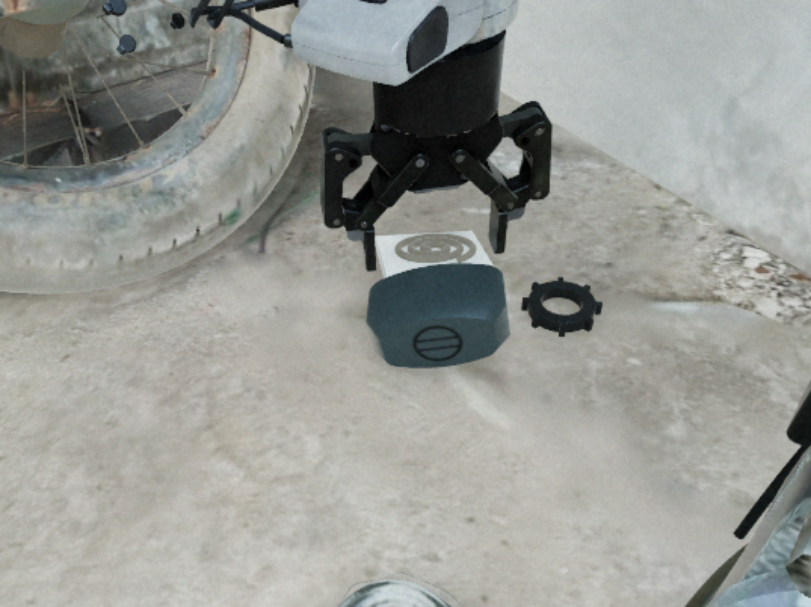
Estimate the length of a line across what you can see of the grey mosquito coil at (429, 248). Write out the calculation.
Real size ~ 6.0 cm
Edges: (394, 248), (476, 248)
Size in pixels = 476 - 394 = 82 px
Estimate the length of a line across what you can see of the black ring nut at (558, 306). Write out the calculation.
Real size ~ 4.5 cm
Edges: (528, 297), (593, 316)
Size in pixels = sqrt((593 - 528)**2 + (316 - 297)**2) = 68 px
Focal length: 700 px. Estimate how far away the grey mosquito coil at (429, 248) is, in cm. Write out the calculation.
Depth = focal length * real size / size in pixels = 700 * 6.0 / 82 = 51.2 cm
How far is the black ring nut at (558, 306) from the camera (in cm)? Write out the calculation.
Depth = focal length * real size / size in pixels = 700 * 4.5 / 68 = 46.3 cm
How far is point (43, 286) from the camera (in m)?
0.496
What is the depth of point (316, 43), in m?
0.335
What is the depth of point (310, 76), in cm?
59.5
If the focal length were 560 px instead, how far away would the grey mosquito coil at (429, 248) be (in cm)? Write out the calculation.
Depth = focal length * real size / size in pixels = 560 * 6.0 / 82 = 41.0 cm
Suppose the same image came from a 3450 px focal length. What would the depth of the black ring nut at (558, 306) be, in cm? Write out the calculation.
Depth = focal length * real size / size in pixels = 3450 * 4.5 / 68 = 228.3 cm
